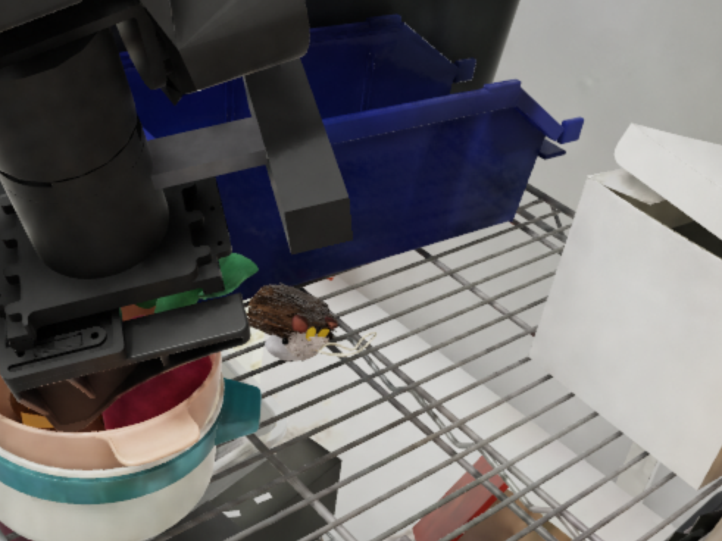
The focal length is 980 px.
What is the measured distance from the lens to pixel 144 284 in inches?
15.20

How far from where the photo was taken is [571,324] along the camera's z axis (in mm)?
609

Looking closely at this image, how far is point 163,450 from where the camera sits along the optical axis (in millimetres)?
415

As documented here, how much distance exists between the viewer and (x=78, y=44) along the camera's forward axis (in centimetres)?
31.7

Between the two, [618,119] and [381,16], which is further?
[618,119]

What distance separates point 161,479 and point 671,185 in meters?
0.311

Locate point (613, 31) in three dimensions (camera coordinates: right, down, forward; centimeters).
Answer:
(35.7, -33.7, 139.8)

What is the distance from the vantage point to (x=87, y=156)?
34.2 cm

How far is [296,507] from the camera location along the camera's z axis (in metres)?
0.507

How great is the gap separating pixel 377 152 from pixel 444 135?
2.33 inches

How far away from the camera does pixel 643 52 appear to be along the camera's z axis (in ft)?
4.505

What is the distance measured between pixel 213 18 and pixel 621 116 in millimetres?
1181

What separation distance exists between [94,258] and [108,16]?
10.1 cm

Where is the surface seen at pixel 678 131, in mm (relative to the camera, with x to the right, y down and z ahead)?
(439, -192, 1368)

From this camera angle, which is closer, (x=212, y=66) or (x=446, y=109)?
(x=212, y=66)

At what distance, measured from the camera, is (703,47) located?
4.290 feet

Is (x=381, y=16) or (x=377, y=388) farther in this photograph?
(x=381, y=16)

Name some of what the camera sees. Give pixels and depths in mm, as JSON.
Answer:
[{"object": "brown shaggy toy", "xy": [290, 340], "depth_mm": 585}, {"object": "white cardboard box", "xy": [674, 353], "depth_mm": 554}]
